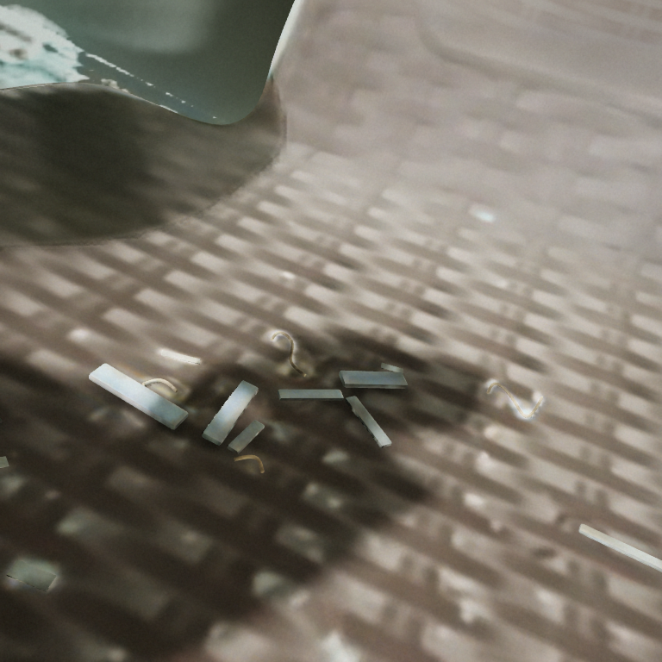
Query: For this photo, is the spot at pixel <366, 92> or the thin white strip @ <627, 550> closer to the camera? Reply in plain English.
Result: Between the spot at pixel <366, 92> and the thin white strip @ <627, 550>, the lens is nearest to the thin white strip @ <627, 550>.
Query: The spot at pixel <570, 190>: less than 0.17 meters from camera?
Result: Nope.
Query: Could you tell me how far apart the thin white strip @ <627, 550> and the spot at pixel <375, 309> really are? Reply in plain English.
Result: The distance from the thin white strip @ <627, 550> to the spot at pixel <375, 309> is 0.122 meters.
